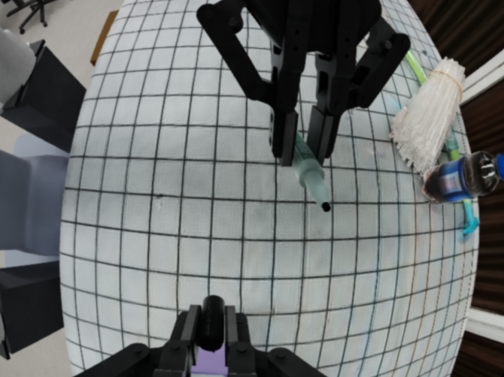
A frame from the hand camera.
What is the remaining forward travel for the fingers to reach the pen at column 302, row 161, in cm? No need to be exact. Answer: ~1 centimeter
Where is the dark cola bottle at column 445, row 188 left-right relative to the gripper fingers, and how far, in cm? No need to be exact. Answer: Right 30 centimeters
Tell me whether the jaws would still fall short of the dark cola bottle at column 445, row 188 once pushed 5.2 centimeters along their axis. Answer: Yep
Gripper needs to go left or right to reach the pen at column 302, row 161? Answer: Right
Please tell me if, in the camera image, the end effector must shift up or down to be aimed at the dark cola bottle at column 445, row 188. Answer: Up
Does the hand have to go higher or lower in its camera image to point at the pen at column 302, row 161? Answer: Up
